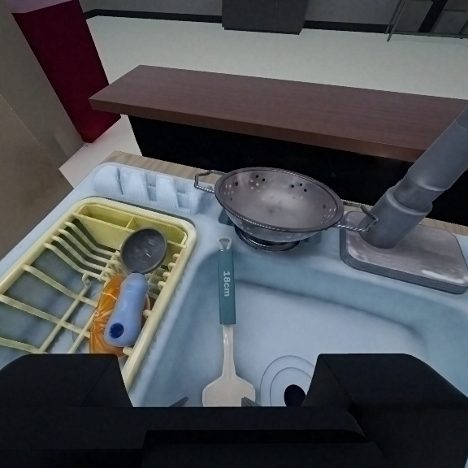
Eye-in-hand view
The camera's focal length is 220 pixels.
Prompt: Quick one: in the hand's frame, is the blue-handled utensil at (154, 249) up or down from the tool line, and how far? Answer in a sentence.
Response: The up/down move of the end effector in its own frame that lines it up with the blue-handled utensil at (154, 249) is 73 mm up.

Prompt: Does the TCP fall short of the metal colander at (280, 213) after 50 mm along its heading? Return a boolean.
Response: True

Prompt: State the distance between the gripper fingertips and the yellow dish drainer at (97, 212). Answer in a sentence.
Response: The gap from the gripper tips to the yellow dish drainer at (97, 212) is around 190 mm.

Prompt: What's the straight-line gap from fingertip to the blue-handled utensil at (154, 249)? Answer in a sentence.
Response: The separation between the fingertips and the blue-handled utensil at (154, 249) measures 115 mm.

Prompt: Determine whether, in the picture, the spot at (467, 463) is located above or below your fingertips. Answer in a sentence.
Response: The spot at (467, 463) appears below the fingertips in the picture.

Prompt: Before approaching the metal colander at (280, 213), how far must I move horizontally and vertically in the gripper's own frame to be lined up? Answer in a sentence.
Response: The in-plane displacement from the gripper axis to the metal colander at (280, 213) amounts to 62 mm to the right and 101 mm up.

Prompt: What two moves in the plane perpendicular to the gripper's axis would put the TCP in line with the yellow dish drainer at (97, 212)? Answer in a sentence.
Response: To line the gripper up with the yellow dish drainer at (97, 212) in its own frame, it should move 116 mm to the left and 100 mm up.

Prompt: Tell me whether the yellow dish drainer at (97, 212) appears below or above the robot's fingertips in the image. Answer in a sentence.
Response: The yellow dish drainer at (97, 212) appears above the robot's fingertips in the image.

